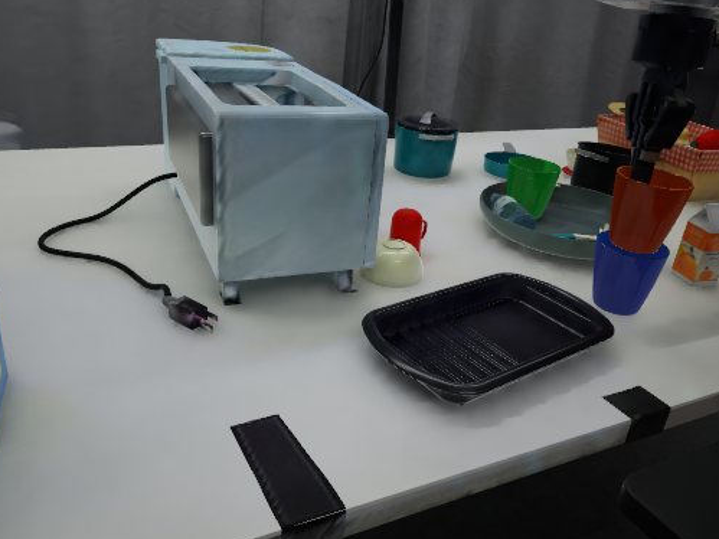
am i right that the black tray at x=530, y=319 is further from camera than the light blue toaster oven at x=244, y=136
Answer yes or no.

Yes.

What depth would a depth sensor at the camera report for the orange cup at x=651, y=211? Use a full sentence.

Looking through the camera, the orange cup at x=651, y=211 is about 26.0 in away.

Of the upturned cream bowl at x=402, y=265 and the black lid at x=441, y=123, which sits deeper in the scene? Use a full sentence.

From the camera's viewpoint, the farther of the upturned cream bowl at x=402, y=265 and the black lid at x=441, y=123 is the black lid.

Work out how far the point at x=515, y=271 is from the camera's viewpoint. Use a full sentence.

Looking through the camera, the point at x=515, y=271 is about 32.2 in away.

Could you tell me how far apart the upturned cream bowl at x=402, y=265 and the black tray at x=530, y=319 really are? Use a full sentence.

Taking depth into account, the upturned cream bowl at x=402, y=265 and the black tray at x=530, y=319 are 6.1 in apart.

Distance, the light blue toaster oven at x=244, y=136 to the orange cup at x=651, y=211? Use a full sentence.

Measured in 3D, the distance from the light blue toaster oven at x=244, y=136 to the orange cup at x=651, y=211 is 16.4 in.

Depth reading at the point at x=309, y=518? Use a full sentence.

The range from the camera to the point at x=309, y=518 is 17.1 in.

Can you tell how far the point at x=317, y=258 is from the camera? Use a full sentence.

From where the picture was taken, the point at x=317, y=258 is about 27.1 in away.

